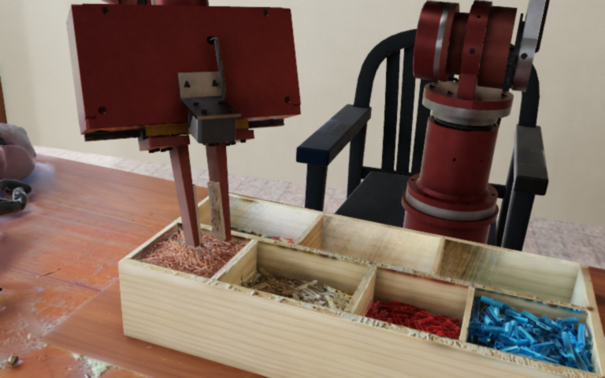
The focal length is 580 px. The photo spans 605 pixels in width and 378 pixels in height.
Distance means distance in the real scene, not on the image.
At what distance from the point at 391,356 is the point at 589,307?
0.140 metres

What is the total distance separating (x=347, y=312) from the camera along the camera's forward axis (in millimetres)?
358

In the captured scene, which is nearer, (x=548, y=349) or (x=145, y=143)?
(x=548, y=349)

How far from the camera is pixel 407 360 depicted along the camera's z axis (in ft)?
1.134

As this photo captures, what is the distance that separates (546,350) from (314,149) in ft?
3.408

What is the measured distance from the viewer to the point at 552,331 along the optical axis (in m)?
0.370

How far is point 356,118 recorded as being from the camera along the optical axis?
1621mm

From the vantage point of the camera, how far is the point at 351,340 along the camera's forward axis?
0.355 meters

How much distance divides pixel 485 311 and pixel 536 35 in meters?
0.473

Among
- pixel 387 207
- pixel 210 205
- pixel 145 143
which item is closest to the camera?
pixel 145 143

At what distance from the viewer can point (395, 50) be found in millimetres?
1723

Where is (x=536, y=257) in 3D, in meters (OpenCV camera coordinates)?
(0.179, 0.052, 0.439)

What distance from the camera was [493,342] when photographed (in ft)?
1.144

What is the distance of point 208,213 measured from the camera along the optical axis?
20.01 inches

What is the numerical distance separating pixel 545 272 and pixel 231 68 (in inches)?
11.03

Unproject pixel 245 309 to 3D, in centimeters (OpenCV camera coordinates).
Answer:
(-3.7, 7.8, 37.4)

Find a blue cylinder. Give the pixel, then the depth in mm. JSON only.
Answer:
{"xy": [569, 350], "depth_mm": 337}

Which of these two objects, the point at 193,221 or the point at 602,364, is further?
the point at 193,221
